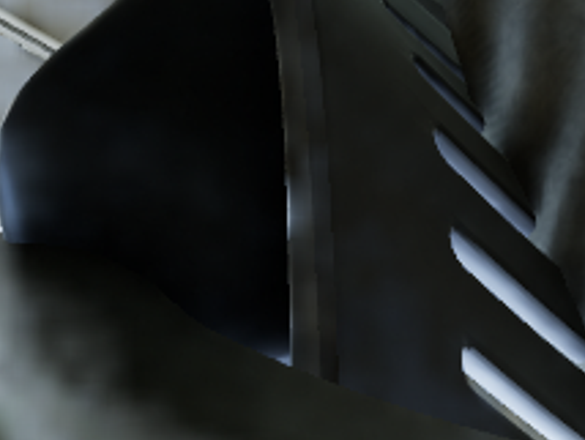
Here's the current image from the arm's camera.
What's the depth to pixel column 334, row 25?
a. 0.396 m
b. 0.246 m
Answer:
b
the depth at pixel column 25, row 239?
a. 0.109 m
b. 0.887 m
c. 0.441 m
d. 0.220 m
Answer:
d
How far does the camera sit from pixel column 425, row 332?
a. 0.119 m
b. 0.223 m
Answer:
b
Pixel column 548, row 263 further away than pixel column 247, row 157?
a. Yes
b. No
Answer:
a
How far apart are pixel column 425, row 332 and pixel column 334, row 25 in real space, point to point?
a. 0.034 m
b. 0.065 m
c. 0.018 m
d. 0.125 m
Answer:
b
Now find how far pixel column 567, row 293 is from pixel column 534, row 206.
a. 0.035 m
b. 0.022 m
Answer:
b
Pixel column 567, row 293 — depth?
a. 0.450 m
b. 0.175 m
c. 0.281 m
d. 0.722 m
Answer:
c
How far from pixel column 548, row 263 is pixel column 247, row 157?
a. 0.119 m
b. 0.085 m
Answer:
b
